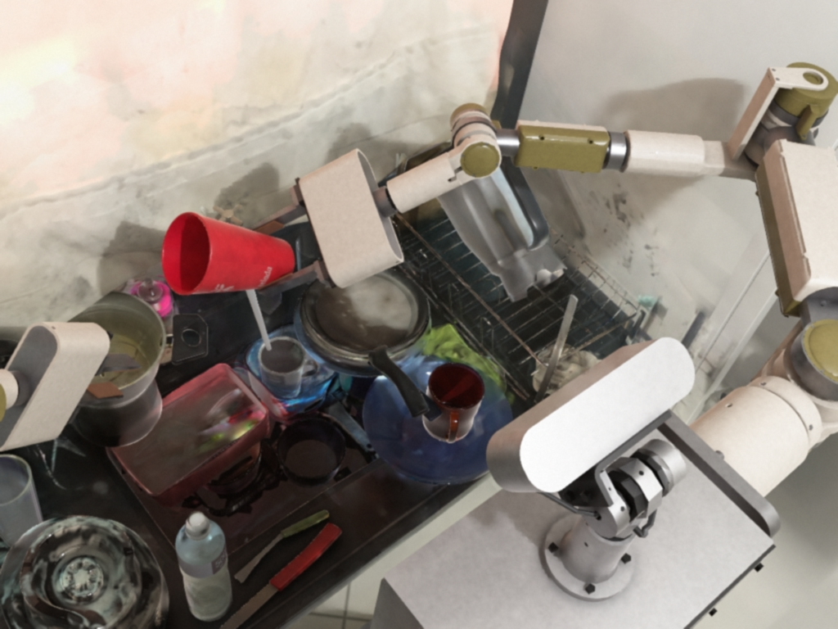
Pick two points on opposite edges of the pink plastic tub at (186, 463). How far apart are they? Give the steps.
Actual size ≈ 22.7 cm
Edges: (134, 481), (250, 389)
Apparent size = √((250 - 134)² + (481 - 389)²) = 148 px
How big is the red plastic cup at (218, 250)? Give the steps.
Actual size ≈ 15.5 cm
Edges: (161, 255), (289, 245)
Apparent size = √((289 - 161)² + (255 - 245)²) = 128 px
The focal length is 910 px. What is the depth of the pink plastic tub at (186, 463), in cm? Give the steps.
Distance = focal length × actual size / apparent size = 910 × 22.7 / 148 = 139.6 cm
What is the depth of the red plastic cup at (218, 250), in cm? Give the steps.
Distance = focal length × actual size / apparent size = 910 × 15.5 / 128 = 110.2 cm
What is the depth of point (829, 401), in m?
0.886
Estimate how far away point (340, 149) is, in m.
1.477
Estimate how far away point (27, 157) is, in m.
1.100
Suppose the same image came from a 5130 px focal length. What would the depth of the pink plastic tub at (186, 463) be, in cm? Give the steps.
Distance = focal length × actual size / apparent size = 5130 × 22.7 / 148 = 786.8 cm
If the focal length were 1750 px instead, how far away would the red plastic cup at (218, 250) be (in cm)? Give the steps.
Distance = focal length × actual size / apparent size = 1750 × 15.5 / 128 = 211.9 cm
